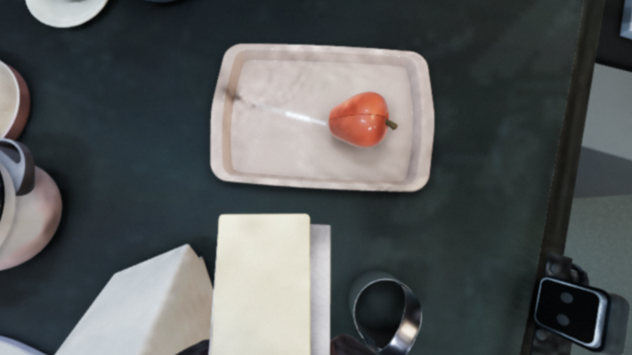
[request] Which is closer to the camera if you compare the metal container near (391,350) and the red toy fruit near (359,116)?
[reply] The metal container.
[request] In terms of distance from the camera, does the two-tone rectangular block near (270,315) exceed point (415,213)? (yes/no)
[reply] No.
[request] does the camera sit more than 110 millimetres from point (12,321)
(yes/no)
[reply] Yes.
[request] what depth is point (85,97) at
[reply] Approx. 26.8 centimetres.
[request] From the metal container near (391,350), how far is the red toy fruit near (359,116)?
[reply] Approx. 17.4 centimetres.
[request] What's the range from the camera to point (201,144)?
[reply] Approx. 25.9 centimetres.
